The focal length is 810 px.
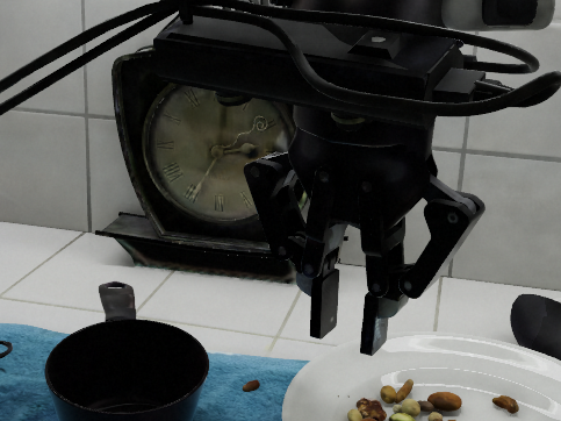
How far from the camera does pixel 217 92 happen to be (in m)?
0.373

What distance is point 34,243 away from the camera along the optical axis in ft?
2.434

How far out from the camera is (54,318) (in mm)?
607

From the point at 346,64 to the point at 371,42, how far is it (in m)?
0.014

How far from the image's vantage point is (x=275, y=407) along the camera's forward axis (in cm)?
49.8

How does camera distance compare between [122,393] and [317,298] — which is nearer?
[317,298]

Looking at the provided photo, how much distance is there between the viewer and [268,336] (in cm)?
59.1

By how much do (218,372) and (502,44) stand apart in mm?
299

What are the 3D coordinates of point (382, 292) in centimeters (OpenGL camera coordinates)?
(5.5, -4.4, -43.6)

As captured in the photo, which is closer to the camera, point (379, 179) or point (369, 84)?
point (369, 84)

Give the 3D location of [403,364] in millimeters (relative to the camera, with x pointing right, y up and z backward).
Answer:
(79, -99, -524)

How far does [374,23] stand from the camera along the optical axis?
321 millimetres

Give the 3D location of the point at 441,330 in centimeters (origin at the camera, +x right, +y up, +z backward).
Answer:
(12.1, -9.0, -60.8)

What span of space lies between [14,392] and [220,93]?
24.9 centimetres

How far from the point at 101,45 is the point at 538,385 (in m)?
0.338

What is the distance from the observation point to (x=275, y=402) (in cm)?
50.3

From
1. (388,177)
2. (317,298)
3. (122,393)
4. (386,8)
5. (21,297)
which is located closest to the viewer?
(386,8)

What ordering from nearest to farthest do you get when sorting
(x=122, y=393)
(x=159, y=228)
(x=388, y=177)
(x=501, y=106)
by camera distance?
(x=501, y=106) → (x=388, y=177) → (x=122, y=393) → (x=159, y=228)

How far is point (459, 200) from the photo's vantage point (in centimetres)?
41.0

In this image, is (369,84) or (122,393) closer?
(369,84)

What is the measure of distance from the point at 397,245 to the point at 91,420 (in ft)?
0.604

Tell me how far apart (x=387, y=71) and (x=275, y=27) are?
5.6cm

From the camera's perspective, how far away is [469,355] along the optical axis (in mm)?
533
